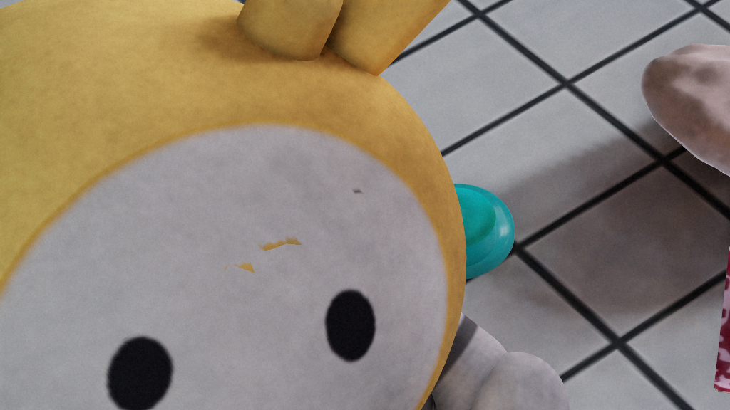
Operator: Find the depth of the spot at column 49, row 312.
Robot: about 26.5 cm
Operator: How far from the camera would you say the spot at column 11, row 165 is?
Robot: about 27.1 cm
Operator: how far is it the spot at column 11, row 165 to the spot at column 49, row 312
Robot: about 2.3 cm
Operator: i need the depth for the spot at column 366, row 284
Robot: about 27.8 cm
